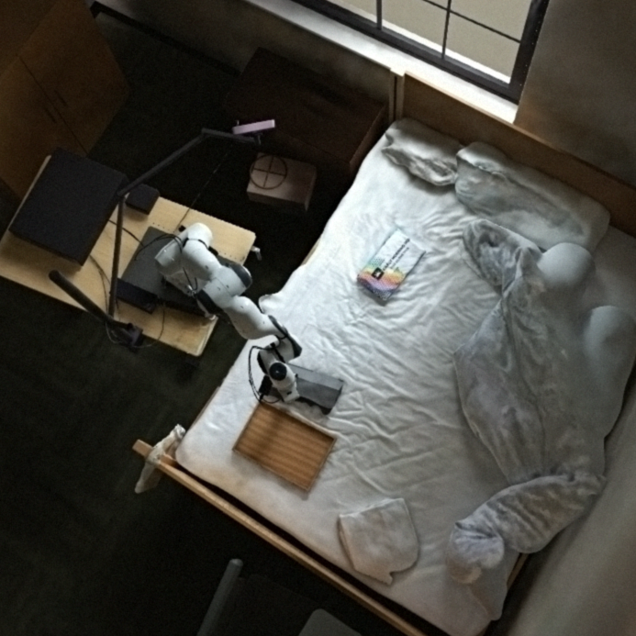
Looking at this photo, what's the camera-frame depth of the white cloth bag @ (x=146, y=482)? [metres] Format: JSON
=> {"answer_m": 3.63}
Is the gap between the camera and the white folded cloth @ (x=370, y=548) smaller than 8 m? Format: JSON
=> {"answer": true}
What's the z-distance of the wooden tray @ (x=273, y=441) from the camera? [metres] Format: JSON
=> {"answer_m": 3.64}
